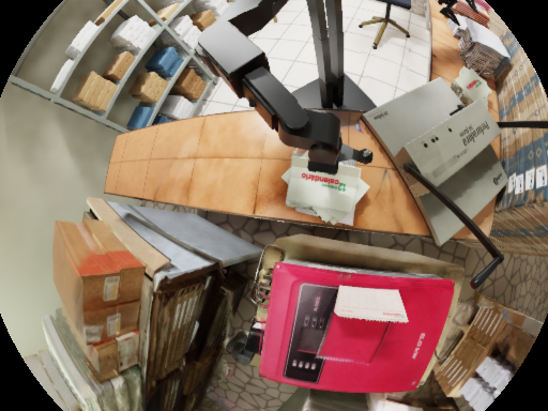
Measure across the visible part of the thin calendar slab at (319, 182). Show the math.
Physical size ≈ 19.5 cm
Endpoints: (291, 176), (355, 190)
Size in pixels = √((355 - 291)² + (190 - 176)²) = 66 px
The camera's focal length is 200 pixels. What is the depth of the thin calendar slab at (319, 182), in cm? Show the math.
Depth = focal length · physical size / size in pixels = 200 · 19.5 / 66 = 59.1 cm
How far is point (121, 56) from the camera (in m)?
0.965
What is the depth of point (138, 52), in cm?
105.5
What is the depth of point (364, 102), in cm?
130.9
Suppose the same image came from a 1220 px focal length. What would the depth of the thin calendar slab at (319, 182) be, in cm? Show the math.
Depth = focal length · physical size / size in pixels = 1220 · 19.5 / 66 = 360.5 cm
